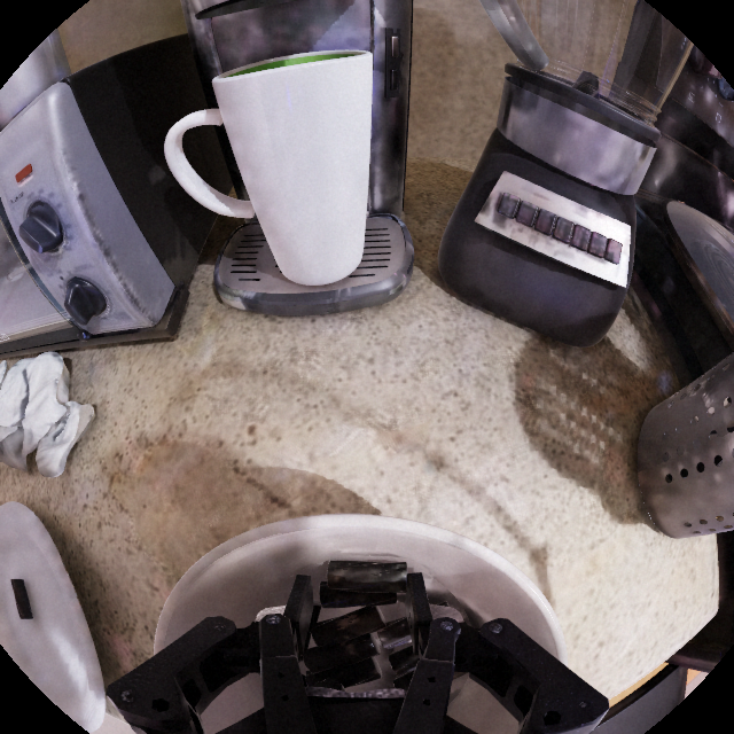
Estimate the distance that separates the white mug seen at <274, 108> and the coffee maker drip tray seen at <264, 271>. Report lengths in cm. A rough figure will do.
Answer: Going straight from the white mug seen at <274, 108> to the coffee maker drip tray seen at <264, 271> covers 14 centimetres.
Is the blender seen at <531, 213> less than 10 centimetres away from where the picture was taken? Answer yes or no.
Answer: no
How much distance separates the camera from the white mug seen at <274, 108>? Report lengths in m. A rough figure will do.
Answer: The white mug seen at <274, 108> has a depth from the camera of 0.10 metres.
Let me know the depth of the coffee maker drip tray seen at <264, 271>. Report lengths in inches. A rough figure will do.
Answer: Along the camera's viewing axis, the coffee maker drip tray seen at <264, 271> is 9 inches out.
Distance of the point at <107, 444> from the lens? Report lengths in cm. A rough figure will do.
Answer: Relative to the camera, the point at <107, 444> sits at a depth of 18 centimetres.
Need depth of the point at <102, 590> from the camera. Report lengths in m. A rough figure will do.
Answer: In this image, the depth of the point at <102, 590> is roughly 0.13 metres.
